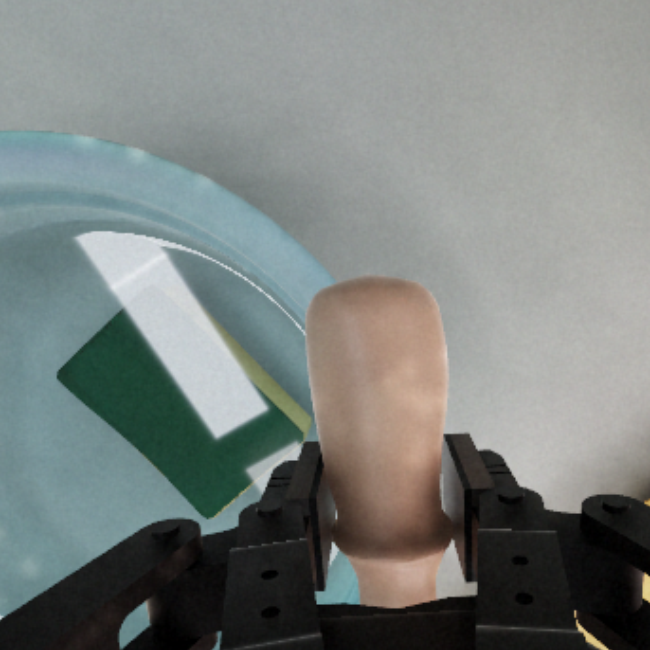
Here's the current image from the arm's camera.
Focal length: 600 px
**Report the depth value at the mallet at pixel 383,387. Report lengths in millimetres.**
Around 121 mm.

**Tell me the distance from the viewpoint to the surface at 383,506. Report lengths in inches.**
Around 5.0 in.

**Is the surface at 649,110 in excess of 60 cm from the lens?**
No.

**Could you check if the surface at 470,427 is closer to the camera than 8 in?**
No.

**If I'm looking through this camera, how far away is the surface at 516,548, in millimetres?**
Around 83 mm.

